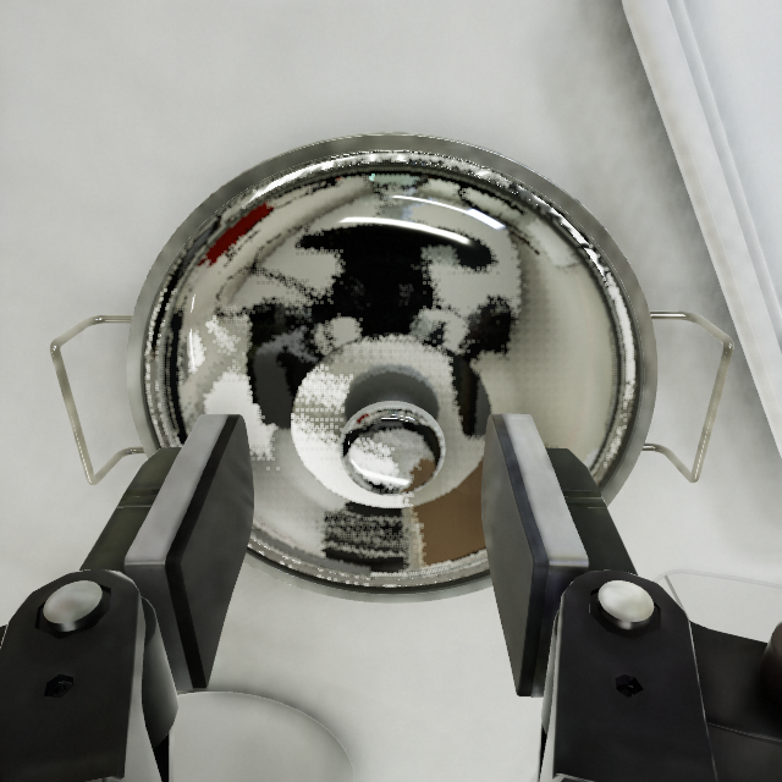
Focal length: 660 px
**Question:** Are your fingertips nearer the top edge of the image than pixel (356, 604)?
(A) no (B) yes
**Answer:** B

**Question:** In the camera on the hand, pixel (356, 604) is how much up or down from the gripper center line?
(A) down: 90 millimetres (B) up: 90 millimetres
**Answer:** A

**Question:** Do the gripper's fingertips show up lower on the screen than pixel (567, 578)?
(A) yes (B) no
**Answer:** B

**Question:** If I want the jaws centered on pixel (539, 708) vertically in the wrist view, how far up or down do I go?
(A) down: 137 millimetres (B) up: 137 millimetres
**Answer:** A

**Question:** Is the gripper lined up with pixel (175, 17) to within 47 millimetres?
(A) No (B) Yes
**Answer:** A

